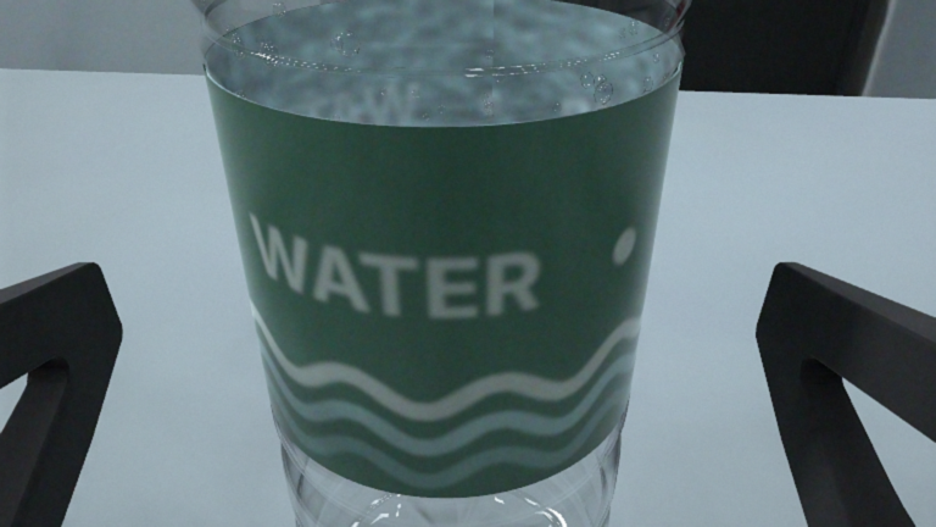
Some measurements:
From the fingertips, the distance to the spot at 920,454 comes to 0.158 meters.
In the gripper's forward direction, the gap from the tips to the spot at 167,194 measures 0.197 meters.
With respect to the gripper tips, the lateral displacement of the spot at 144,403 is 0.090 meters left.
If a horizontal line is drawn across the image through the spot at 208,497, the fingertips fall above it.
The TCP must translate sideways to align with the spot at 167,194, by 0.132 meters left.
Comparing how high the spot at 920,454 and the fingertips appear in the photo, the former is lower.
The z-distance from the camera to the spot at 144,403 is 0.208 meters.
